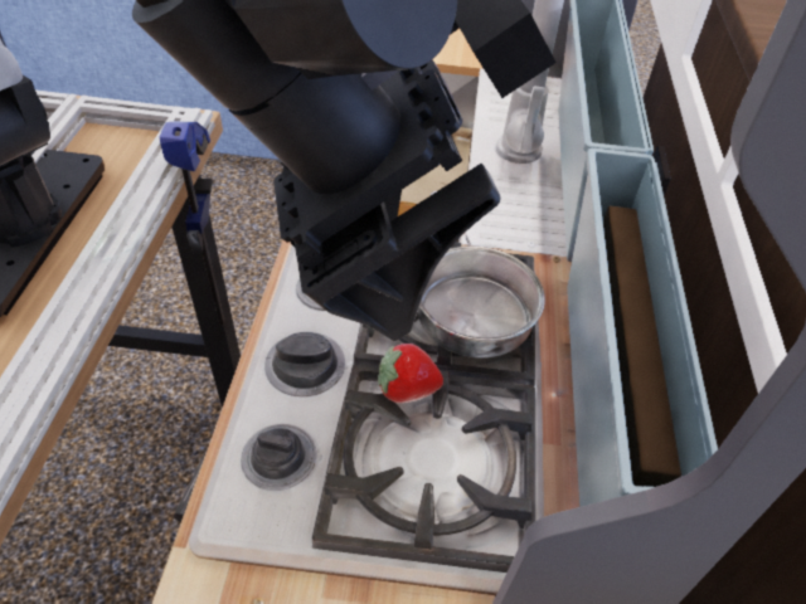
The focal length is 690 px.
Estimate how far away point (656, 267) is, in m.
0.410
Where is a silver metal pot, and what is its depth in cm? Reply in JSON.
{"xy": [494, 317], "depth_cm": 53.3}
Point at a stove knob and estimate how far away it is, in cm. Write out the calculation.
Position in the image: (283, 448)
Edge pixels: (250, 453), (304, 453)
Span in pixels = 304 − 250 = 54 px
Physical span ≈ 3.4 cm
Depth = focal length × physical span ÷ span in pixels = 690 × 3.4 ÷ 54 = 43.4 cm
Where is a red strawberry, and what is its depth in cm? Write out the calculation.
Position in the image: (397, 381)
Edge pixels: (391, 347), (421, 398)
Span in pixels = √((421 − 391)² + (398 − 347)²) = 59 px
Physical span ≈ 4.0 cm
Depth = focal length × physical span ÷ span in pixels = 690 × 4.0 ÷ 59 = 46.8 cm
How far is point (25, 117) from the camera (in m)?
0.500
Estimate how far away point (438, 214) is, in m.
0.309
